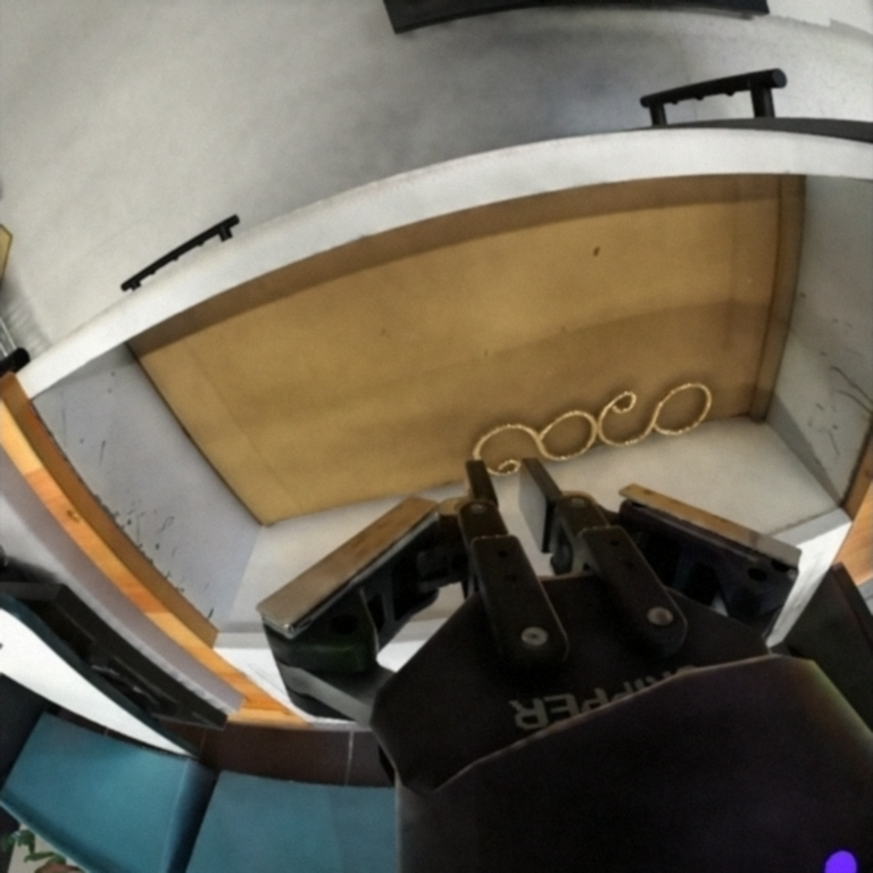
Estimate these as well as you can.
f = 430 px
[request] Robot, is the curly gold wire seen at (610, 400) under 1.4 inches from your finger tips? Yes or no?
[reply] No
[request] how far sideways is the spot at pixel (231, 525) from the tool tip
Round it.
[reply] 6 inches to the left
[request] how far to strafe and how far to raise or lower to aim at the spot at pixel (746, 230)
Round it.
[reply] 4 inches to the right, 4 inches up
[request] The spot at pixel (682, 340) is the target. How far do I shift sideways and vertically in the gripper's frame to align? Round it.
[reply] 4 inches to the right, 2 inches up
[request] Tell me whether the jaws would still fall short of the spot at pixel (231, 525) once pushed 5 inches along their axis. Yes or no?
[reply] No
